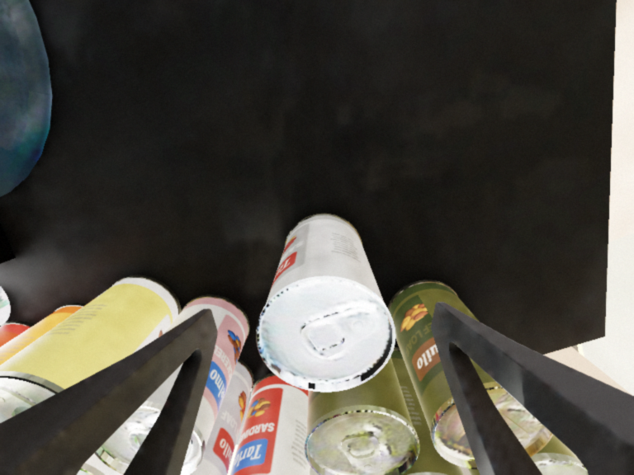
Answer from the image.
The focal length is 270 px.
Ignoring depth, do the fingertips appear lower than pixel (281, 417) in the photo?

No.

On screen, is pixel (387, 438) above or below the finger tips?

Below.

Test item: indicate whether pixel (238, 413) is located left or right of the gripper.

Left.

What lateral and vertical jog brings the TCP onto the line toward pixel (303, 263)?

0.3 inches left; 0.7 inches up.

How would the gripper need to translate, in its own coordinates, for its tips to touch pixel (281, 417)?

1.1 inches left; 4.7 inches down; 1.1 inches forward.

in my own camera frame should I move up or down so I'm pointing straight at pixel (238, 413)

Down.

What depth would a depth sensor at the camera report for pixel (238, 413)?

7.5 inches.

